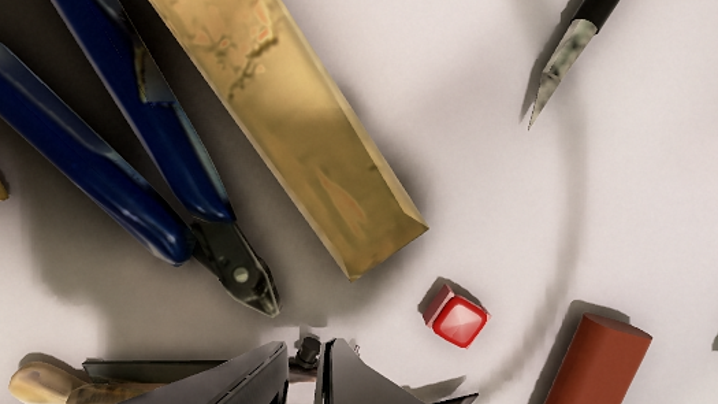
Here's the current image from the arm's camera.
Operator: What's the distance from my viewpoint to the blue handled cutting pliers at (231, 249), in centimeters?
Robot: About 11.9 centimeters.
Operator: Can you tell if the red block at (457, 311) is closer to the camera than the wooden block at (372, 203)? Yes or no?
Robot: No.
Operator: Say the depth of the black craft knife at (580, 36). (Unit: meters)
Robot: About 0.108 meters.
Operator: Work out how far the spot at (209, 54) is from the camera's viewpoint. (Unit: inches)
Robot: About 3.5 inches.
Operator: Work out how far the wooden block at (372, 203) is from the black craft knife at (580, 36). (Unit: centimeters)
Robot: About 7.6 centimeters.
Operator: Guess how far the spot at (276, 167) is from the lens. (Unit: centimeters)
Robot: About 9.5 centimeters.
